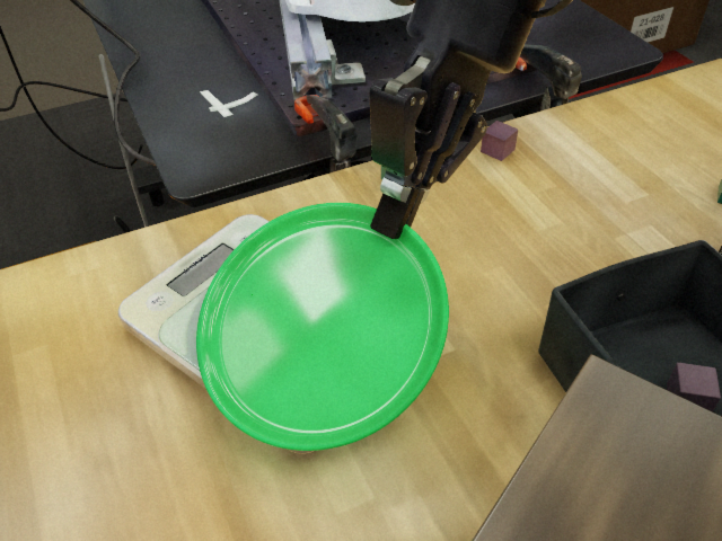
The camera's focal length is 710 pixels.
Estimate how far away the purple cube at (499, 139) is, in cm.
69.0
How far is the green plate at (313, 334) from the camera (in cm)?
47.1
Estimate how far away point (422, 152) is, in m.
0.46
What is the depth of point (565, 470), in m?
0.31
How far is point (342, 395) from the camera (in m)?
0.45
